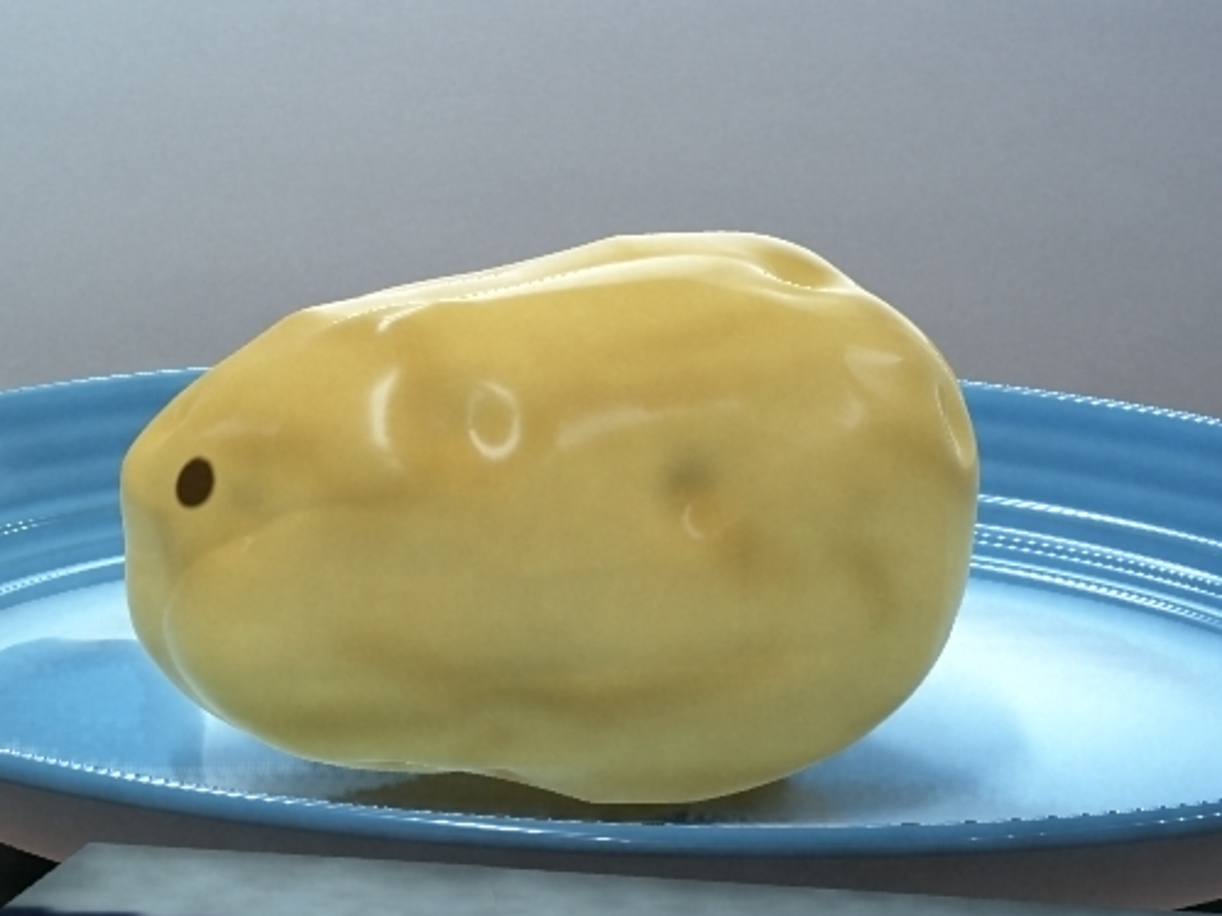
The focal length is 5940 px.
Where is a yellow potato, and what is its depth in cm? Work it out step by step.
Pixel: (446, 498)
Edge pixels: (123, 518), (976, 518)
Size in pixels = 976 - 123 = 853 px
Actual size ≈ 8.4 cm
Distance = focal length · actual size / size in pixels = 5940 · 8.4 / 853 = 58.5 cm
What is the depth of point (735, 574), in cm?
57.1
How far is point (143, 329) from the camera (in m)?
0.85
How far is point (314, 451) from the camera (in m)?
0.56
